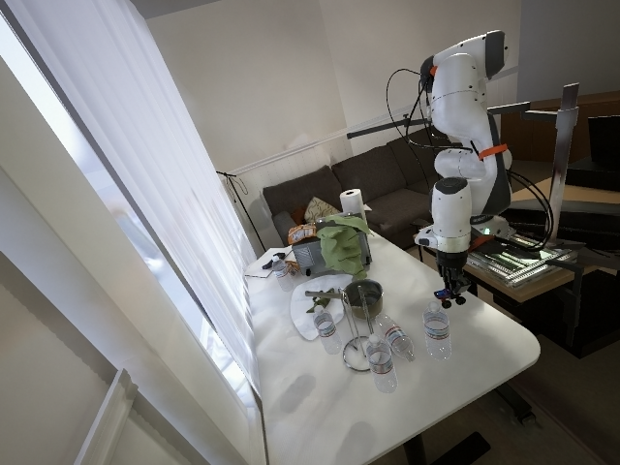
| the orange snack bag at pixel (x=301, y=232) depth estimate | 122 cm. |
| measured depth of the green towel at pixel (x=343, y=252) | 108 cm. |
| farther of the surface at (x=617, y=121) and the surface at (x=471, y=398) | The surface at (x=617, y=121). |
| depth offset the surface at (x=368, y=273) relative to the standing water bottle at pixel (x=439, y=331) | 50 cm. |
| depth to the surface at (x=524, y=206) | 100 cm. |
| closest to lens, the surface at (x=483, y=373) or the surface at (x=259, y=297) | The surface at (x=483, y=373). |
